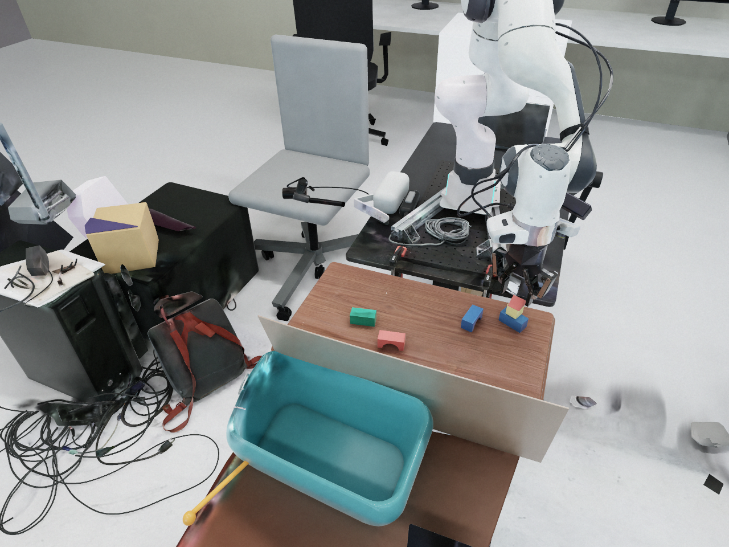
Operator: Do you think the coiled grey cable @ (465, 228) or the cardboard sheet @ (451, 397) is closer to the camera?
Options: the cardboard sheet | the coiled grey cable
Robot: the cardboard sheet
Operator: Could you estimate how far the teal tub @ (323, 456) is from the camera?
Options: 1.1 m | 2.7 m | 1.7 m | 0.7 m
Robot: 1.1 m
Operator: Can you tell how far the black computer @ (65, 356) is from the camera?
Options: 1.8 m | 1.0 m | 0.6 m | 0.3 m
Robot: 1.8 m
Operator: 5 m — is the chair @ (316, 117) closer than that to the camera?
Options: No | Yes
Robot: Yes
